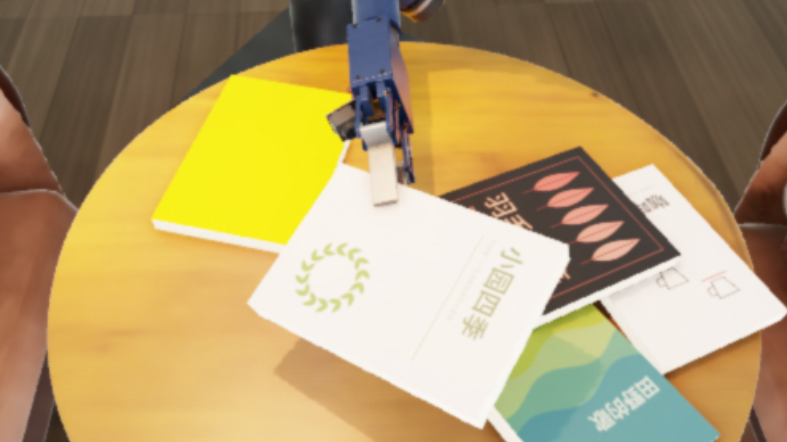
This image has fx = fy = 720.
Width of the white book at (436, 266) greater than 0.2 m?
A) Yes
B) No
B) No
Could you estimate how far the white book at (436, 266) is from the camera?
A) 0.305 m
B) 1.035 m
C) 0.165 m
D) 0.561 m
D) 0.561 m
